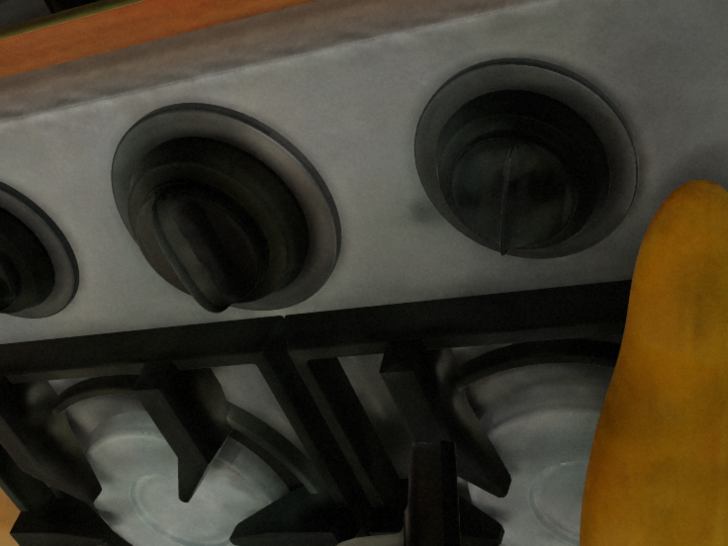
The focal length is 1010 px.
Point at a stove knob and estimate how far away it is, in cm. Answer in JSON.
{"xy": [513, 190], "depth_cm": 20.6}
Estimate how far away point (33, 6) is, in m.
0.39
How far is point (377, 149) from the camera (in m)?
0.23
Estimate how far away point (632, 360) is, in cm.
19.6
